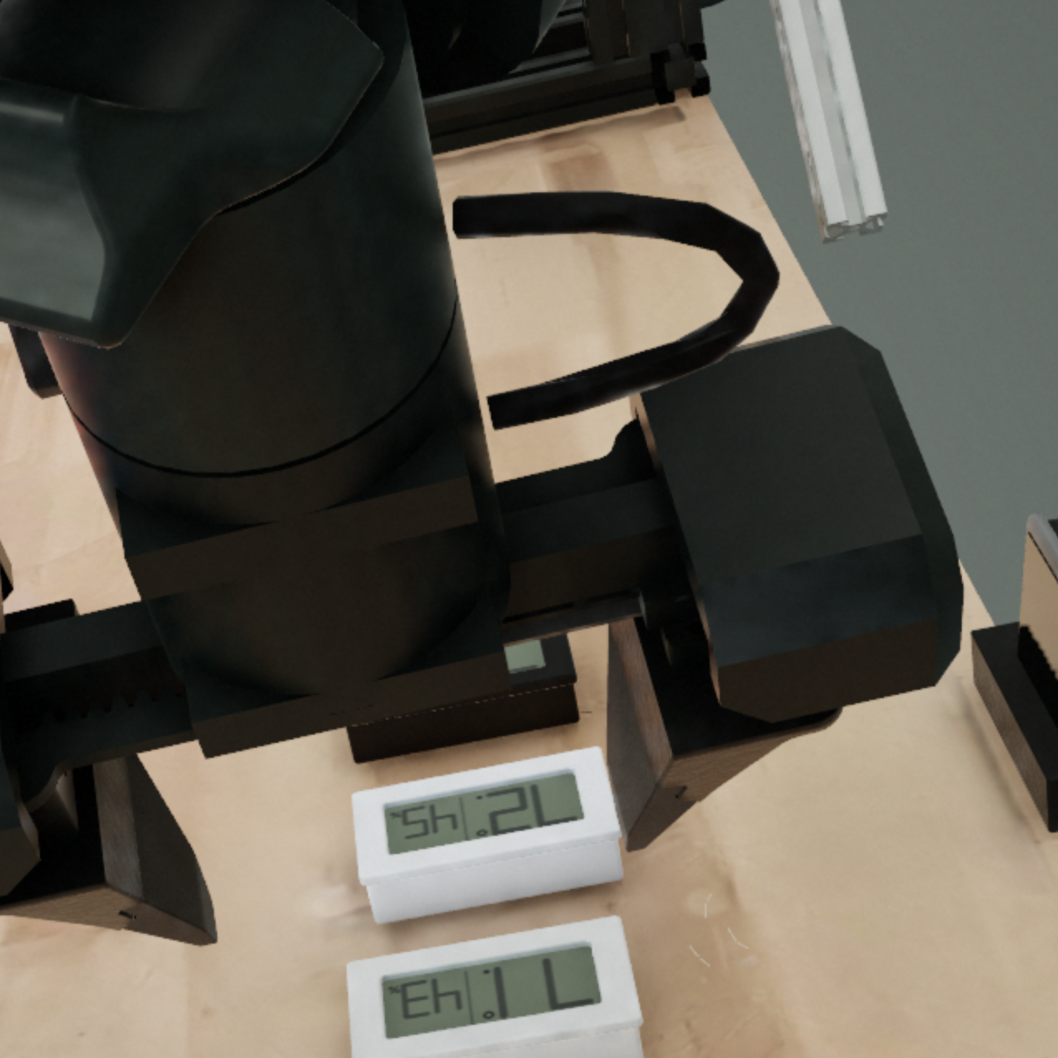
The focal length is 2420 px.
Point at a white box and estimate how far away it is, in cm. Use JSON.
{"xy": [577, 970], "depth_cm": 48.8}
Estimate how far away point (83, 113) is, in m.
0.264
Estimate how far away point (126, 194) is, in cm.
26.8
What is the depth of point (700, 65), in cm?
89.2
